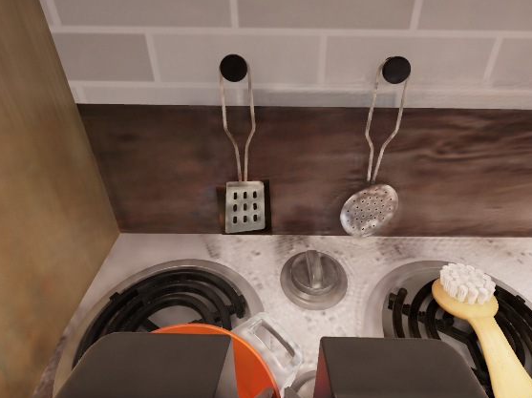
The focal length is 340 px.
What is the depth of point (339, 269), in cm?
27.9
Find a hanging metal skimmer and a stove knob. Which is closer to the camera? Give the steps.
Hanging metal skimmer: pixel (349, 226), depth ~ 28.3 cm
Stove knob: pixel (320, 277), depth ~ 25.6 cm
Depths: 25.6 < 28.3
Closer to the camera: stove knob
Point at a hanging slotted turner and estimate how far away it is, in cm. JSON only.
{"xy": [249, 185], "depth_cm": 27.2}
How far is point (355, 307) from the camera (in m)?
0.26
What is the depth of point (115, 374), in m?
0.04
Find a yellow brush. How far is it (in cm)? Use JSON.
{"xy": [513, 385], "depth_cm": 18.8}
